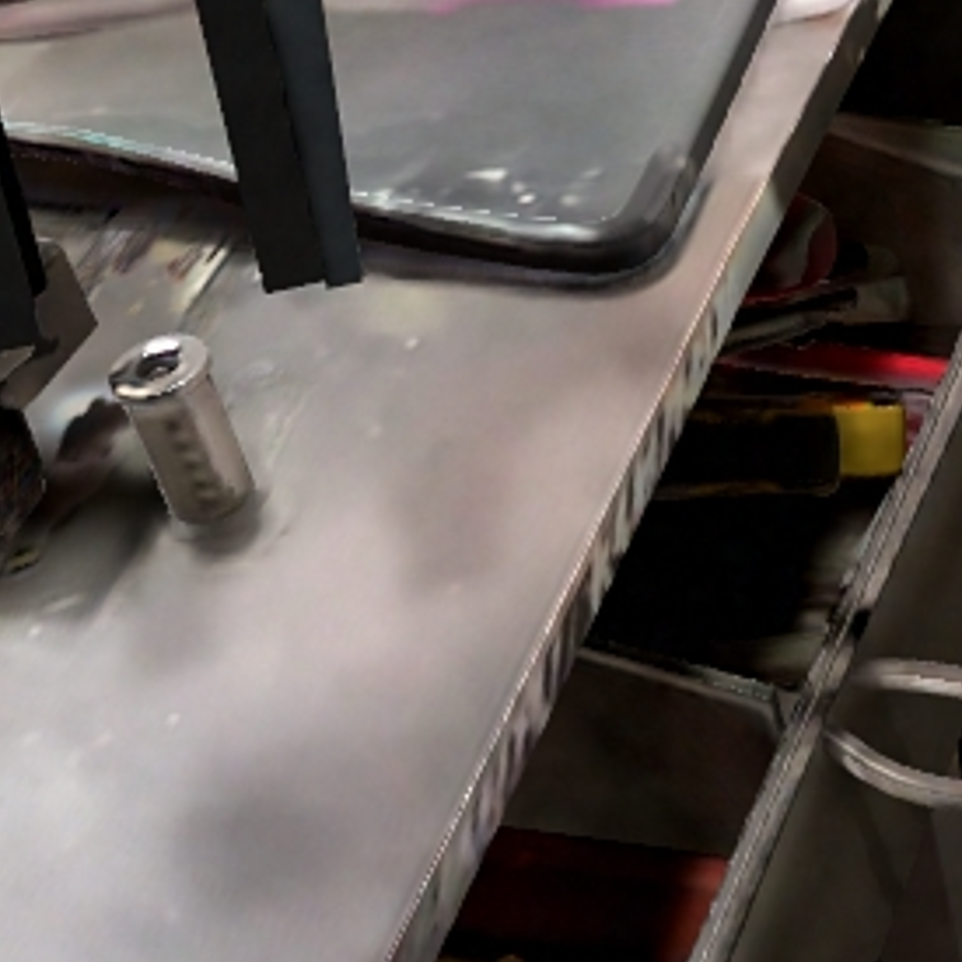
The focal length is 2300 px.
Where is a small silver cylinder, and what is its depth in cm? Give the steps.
Pixel: (204, 474)
Opposite edges: (146, 343), (229, 514)
Span in the image = √((229 − 146)² + (514 − 343)²) = 190 px
Real span ≈ 3.0 cm
Depth = focal length × real span ÷ span in the image = 2300 × 3.0 ÷ 190 = 36.3 cm
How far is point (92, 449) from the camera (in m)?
0.379
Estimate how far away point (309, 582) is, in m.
0.343
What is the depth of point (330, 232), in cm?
27.8
